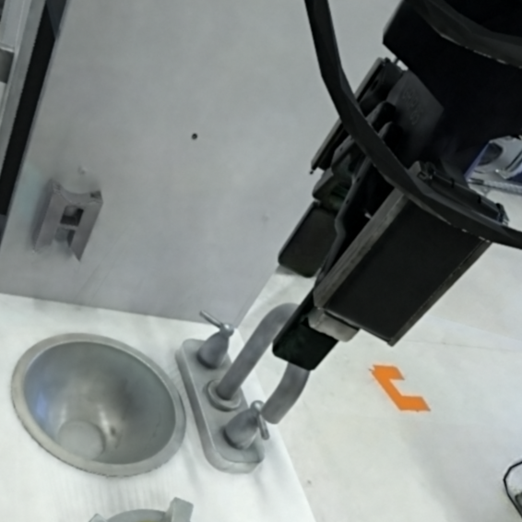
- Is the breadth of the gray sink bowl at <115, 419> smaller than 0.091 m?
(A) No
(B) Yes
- A
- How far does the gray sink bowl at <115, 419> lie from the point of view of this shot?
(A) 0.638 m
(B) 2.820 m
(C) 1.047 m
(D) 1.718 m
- A
